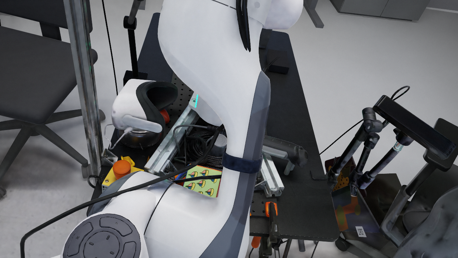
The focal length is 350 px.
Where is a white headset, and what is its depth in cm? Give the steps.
Location: (128, 105)
Endpoints: (112, 104), (165, 126)
Apparent size = sqrt((165 - 112)**2 + (126 - 104)**2) = 57 px
Physical size ~ 13.7 cm
Depth = focal length * physical size / apparent size = 350 * 13.7 / 57 = 84.1 cm
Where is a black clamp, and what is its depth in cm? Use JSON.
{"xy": [274, 233], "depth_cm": 76.7}
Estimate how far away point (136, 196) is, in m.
0.38
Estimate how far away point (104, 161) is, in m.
0.86
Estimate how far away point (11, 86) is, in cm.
130.8
